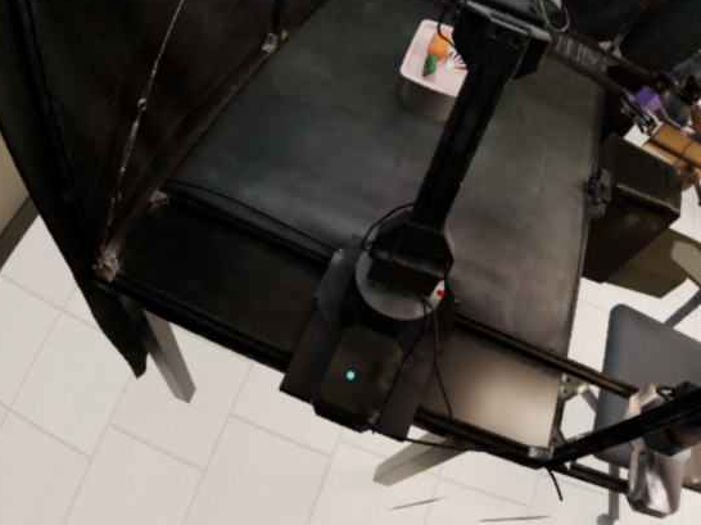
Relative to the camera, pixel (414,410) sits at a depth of 27.3 inches.
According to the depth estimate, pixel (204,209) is 32.0 inches from the camera.
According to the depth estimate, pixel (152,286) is 29.0 inches from the camera.
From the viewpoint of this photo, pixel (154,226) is 31.8 inches away.
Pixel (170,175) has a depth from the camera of 33.1 inches.
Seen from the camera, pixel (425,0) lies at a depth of 49.7 inches.
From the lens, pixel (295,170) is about 35.7 inches away.
